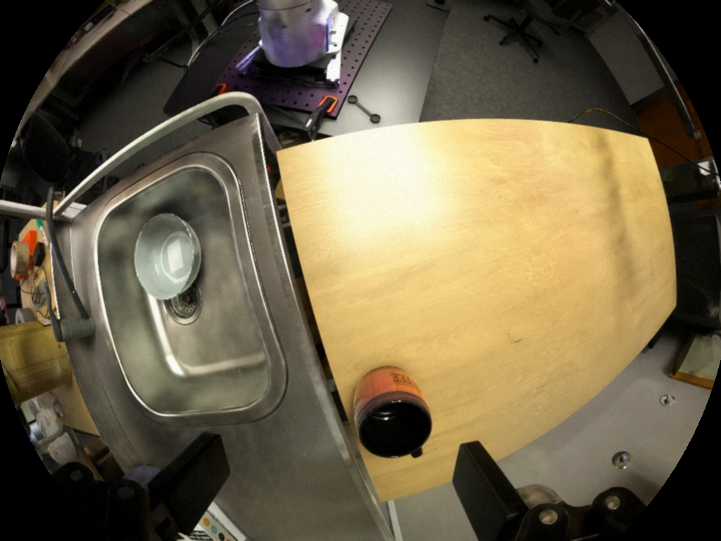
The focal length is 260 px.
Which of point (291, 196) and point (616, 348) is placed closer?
point (291, 196)

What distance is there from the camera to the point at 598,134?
0.384 m

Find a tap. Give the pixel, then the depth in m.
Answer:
(88, 328), 0.296 m

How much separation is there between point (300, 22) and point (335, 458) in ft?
2.443

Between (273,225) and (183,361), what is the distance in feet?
1.396

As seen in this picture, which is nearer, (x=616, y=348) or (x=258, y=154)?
(x=258, y=154)

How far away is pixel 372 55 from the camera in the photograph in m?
0.431

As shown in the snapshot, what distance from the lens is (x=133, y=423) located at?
1.066 feet

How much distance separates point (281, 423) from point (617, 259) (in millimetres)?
778

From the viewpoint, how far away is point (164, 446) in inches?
12.99

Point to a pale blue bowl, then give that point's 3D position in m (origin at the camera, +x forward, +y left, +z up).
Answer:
(166, 253), at (0.463, 0.439, 0.039)

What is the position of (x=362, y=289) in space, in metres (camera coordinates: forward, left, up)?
(0.348, -0.003, -0.025)

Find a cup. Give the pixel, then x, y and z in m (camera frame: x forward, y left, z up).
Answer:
(392, 434), at (0.300, -0.044, -0.225)

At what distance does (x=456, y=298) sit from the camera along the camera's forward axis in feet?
1.169

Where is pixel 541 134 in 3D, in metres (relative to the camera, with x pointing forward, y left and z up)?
(0.369, -0.361, 0.271)

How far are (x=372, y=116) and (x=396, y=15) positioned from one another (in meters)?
0.389

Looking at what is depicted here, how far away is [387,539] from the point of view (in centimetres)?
35.9

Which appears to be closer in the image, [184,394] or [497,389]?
[497,389]

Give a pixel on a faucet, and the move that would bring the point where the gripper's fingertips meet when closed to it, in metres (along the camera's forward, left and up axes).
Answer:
[76, 300], offset (0.188, 0.542, 0.011)

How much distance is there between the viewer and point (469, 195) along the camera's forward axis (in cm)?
35.7

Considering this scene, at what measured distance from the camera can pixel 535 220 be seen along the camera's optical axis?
14.41 inches
